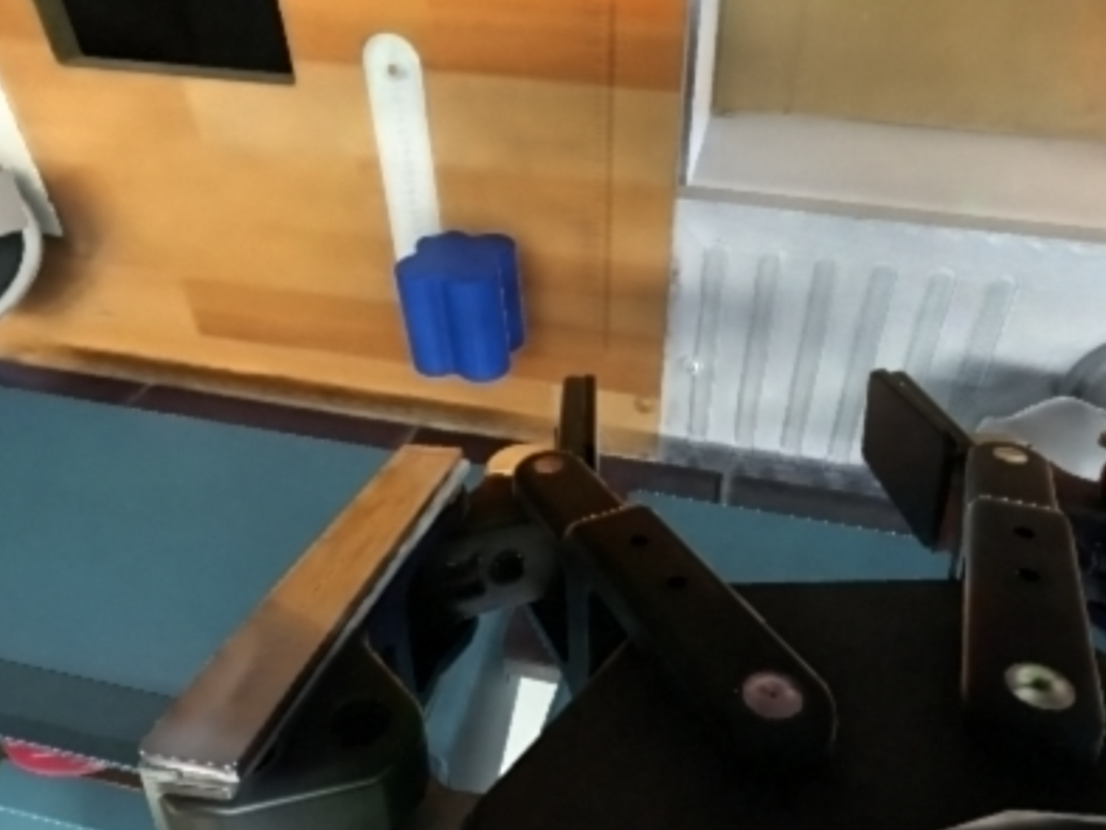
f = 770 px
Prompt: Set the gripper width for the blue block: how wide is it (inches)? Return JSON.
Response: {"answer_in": 1.6}

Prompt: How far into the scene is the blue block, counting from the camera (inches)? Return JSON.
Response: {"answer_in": 9.7}

